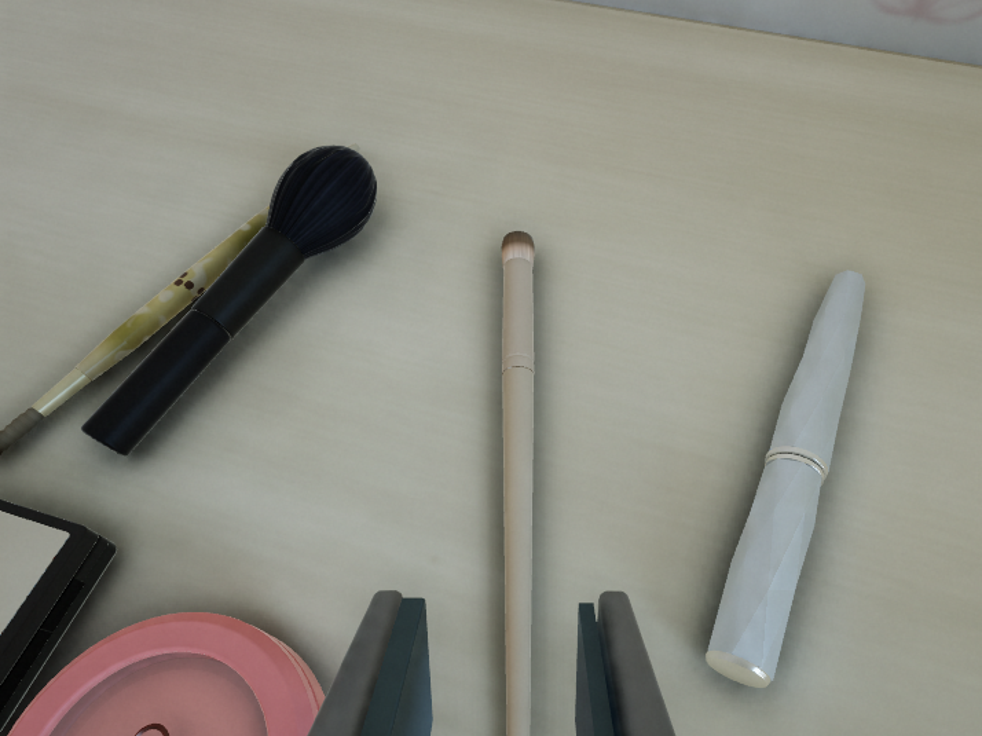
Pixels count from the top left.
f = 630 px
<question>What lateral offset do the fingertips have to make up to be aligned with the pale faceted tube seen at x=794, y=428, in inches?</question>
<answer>Maybe 2.6 inches right.</answer>
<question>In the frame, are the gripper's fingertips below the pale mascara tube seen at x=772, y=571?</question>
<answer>Yes.</answer>
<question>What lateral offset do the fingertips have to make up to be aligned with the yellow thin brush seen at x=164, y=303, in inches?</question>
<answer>Maybe 4.0 inches left.</answer>
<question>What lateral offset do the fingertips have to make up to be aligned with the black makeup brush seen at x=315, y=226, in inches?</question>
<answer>Maybe 2.2 inches left.</answer>
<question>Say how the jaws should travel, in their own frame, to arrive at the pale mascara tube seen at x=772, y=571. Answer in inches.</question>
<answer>Shift 2.1 inches right, 0.5 inches down and 1.6 inches forward.</answer>
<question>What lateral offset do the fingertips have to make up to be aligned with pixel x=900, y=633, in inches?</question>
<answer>Maybe 3.4 inches right.</answer>
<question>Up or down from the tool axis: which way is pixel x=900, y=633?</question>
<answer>In the gripper's own frame, the vertical direction toward pixel x=900, y=633 is down.</answer>
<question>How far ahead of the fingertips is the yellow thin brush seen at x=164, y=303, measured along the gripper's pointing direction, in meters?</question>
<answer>0.107 meters from the fingertips.</answer>
